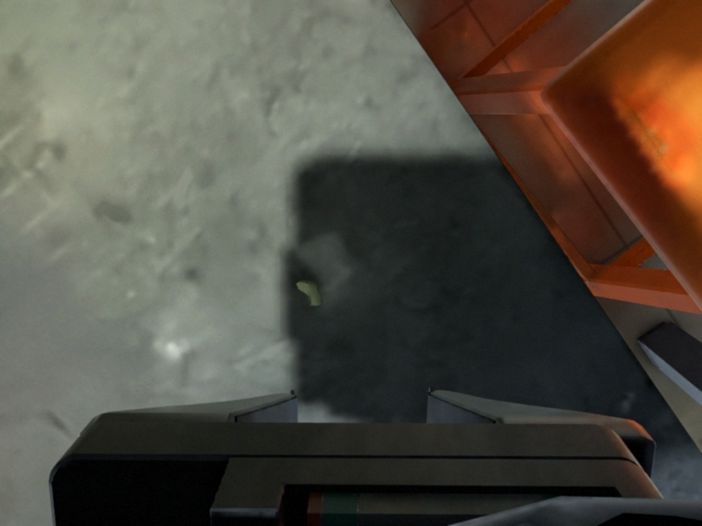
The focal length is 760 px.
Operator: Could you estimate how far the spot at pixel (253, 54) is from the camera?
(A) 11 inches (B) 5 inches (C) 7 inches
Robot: C
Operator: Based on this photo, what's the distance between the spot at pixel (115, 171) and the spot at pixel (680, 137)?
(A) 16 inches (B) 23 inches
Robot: B
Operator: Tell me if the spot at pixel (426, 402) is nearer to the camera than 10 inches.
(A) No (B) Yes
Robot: B
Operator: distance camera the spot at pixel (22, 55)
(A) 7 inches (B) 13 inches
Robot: A
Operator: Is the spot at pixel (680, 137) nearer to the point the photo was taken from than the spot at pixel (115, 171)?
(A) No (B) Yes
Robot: A
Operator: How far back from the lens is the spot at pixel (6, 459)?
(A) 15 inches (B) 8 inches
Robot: B
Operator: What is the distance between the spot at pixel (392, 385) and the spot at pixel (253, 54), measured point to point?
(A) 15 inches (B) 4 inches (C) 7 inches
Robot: B
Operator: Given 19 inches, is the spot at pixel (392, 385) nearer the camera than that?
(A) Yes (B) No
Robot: A
